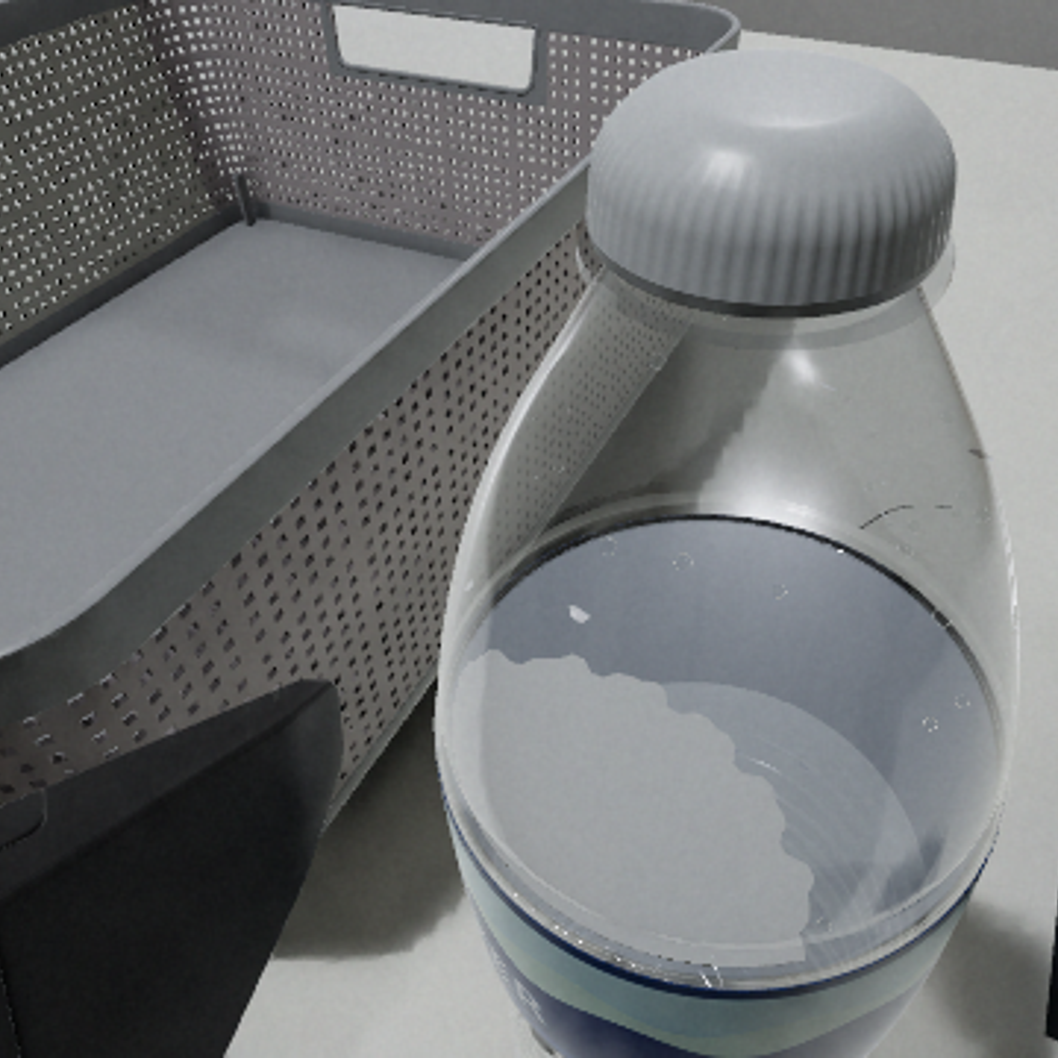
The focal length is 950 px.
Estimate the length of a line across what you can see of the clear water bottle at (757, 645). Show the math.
Physical span ≈ 5.2 cm
Edge pixels: (444, 631), (1022, 658)
Span in the image = √((1022 - 444)² + (658 - 631)²) = 579 px
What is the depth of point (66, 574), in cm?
31.6
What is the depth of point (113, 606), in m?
0.144
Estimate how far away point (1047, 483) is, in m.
0.347
